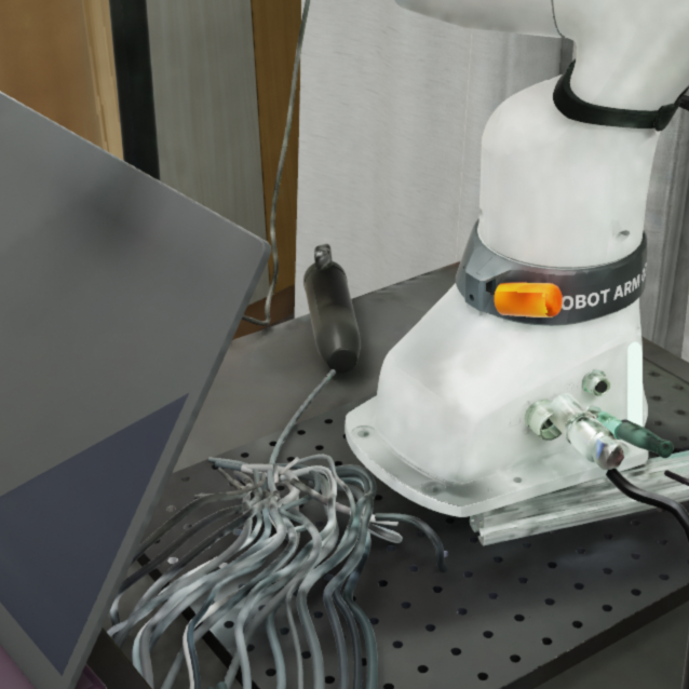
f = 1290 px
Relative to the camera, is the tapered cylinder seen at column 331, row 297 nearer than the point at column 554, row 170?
No

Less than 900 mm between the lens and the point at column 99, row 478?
Yes

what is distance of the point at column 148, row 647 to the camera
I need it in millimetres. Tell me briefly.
783 mm from the camera.

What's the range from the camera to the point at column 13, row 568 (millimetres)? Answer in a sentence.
Its depth is about 642 mm.

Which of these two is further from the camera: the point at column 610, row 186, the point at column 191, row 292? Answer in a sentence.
The point at column 610, row 186 is the more distant one.

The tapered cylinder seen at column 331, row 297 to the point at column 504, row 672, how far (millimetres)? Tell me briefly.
Around 445 mm, point to point.

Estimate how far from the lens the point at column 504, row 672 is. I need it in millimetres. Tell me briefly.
Estimated at 775 mm.

